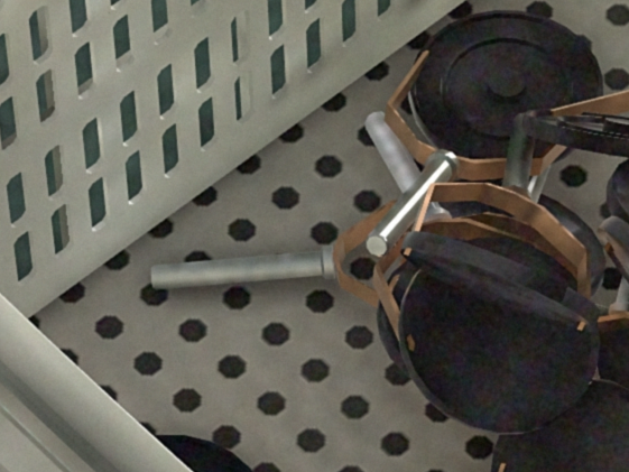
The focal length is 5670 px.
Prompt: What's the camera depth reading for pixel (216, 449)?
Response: 189 cm

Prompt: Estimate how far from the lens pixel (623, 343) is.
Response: 189 cm

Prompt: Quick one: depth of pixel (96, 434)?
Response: 158 cm

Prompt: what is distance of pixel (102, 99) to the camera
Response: 187 cm

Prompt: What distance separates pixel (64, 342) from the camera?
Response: 192 cm

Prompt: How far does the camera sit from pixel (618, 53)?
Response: 199 cm

